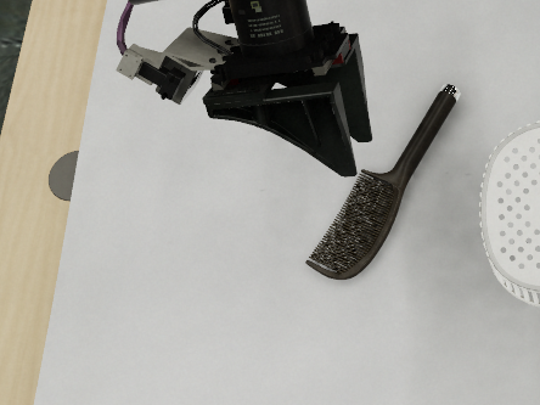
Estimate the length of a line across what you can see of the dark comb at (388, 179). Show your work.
True size ~ 21.6 cm
Edges: (329, 278), (446, 83)
Apparent size = sqrt((446 - 329)**2 + (278 - 83)**2) = 227 px
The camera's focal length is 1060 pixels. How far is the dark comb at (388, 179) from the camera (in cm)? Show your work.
Depth = focal length * true size / apparent size = 1060 * 21.6 / 227 = 100.9 cm
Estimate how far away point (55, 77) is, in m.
1.116
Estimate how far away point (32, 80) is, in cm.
111.9
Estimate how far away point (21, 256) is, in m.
1.014
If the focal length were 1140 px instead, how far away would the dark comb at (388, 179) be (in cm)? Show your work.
Depth = focal length * true size / apparent size = 1140 * 21.6 / 227 = 108.5 cm
